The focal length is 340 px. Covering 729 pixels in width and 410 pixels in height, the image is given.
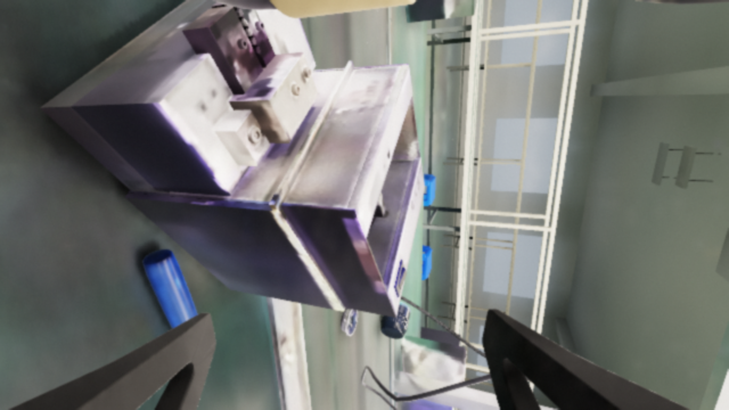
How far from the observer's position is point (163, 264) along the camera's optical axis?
0.680 feet

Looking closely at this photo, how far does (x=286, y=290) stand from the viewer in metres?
0.243

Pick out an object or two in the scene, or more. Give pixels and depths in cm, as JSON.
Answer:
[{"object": "small round component", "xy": [347, 322], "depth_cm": 52.4}, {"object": "silver screw feeder", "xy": [246, 195], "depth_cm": 17.0}]

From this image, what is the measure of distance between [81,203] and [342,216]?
0.142m

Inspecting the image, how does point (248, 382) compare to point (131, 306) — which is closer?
point (131, 306)

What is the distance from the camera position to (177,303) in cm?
21.9

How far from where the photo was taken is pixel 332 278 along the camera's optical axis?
211 mm

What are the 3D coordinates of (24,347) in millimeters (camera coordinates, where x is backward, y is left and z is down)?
(-160, 161, 68)

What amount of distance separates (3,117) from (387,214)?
0.207 metres

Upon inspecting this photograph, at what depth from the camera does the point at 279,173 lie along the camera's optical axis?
175 millimetres

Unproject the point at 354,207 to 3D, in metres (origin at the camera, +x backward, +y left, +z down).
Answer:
(-0.148, 0.004, 0.001)

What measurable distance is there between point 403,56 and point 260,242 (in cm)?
68.6

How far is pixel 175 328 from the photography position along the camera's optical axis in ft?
0.308

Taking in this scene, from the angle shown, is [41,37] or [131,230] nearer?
[41,37]

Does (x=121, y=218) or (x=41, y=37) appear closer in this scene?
(x=41, y=37)

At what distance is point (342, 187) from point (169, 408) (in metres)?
0.102

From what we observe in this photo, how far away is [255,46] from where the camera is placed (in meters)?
0.167

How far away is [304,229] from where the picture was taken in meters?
0.171
